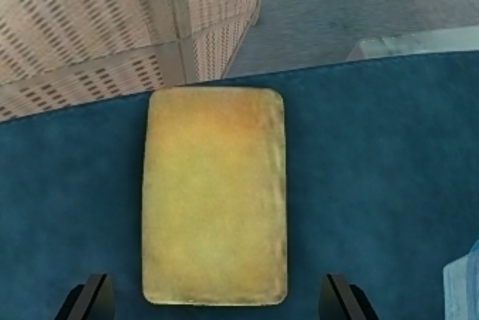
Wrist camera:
true length of the yellow sponge	10.8 cm.
the yellow sponge grip opening	6.8 cm.
the yellow sponge camera distance	16.7 cm.
